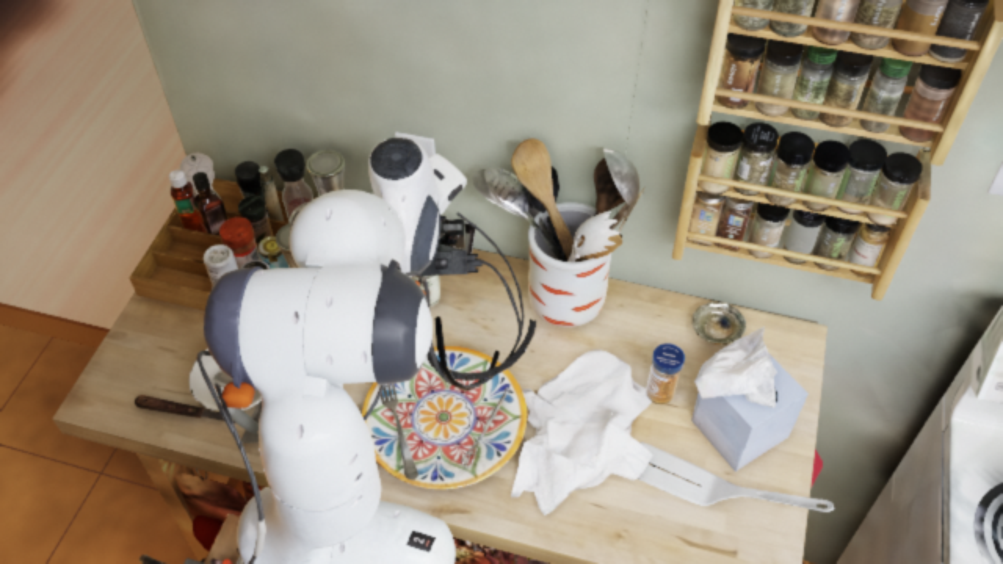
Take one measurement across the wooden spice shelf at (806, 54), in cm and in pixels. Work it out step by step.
Physical size ≈ 32.2 cm
Edges: (711, 38), (979, 84)
Size in the image = √((979 − 711)² + (84 − 38)²) = 272 px
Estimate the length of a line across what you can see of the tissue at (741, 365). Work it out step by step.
Physical size ≈ 10.4 cm
Edges: (704, 364), (774, 367)
Size in the image = √((774 − 704)² + (367 − 364)²) = 70 px
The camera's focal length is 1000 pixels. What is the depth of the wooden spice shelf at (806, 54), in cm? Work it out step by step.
Depth = focal length × physical size / size in the image = 1000 × 32.2 / 272 = 118.4 cm
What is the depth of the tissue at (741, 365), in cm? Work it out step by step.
Depth = focal length × physical size / size in the image = 1000 × 10.4 / 70 = 148.6 cm
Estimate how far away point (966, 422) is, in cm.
160.7
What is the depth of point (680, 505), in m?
1.531
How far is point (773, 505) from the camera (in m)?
1.531
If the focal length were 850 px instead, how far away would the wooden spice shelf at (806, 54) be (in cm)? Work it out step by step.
Depth = focal length × physical size / size in the image = 850 × 32.2 / 272 = 100.6 cm
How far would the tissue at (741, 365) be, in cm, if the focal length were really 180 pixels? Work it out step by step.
Depth = focal length × physical size / size in the image = 180 × 10.4 / 70 = 26.7 cm
